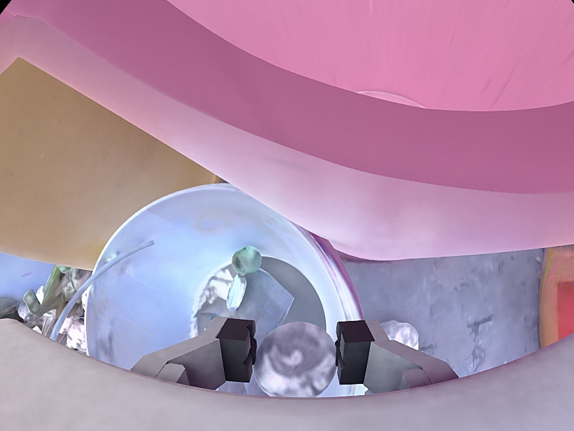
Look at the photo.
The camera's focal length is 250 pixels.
pixel (87, 243) further than 9 in from cam
Write 1 for yes and 0 for no.
0

Between pixel (46, 300) and pixel (87, 243), what's the distance? Give it in inches.
About 7.0 in.

How far does pixel (59, 227) sit from pixel (330, 13)? Give it in inches.
About 12.0 in.

